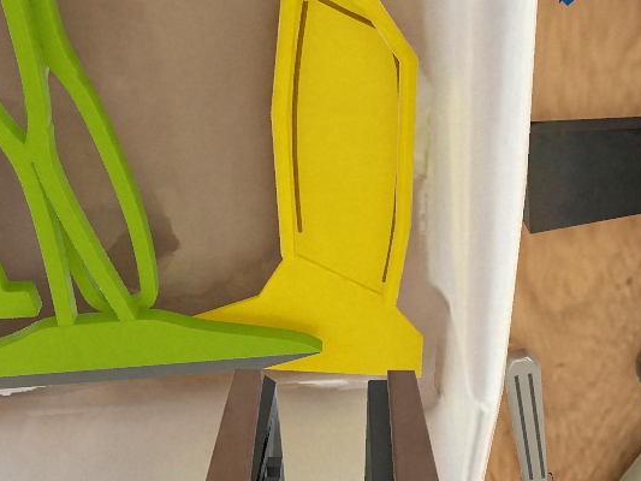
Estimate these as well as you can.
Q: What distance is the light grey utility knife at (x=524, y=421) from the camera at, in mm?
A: 350 millimetres
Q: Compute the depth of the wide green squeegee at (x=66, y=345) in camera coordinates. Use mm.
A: 309 millimetres
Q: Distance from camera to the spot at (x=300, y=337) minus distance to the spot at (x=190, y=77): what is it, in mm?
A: 57 millimetres
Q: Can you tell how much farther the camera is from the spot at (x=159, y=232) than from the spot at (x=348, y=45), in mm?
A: 49 millimetres
